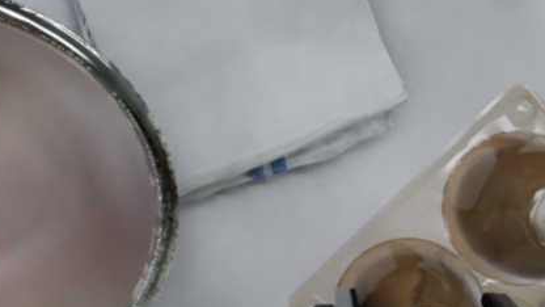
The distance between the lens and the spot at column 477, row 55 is 36 centimeters.
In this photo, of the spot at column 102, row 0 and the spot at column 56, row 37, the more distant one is the spot at column 102, row 0.
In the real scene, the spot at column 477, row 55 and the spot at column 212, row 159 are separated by 20 centimeters, point to point.
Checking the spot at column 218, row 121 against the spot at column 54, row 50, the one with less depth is the spot at column 54, row 50.
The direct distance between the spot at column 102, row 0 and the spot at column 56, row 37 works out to 7 centimeters.
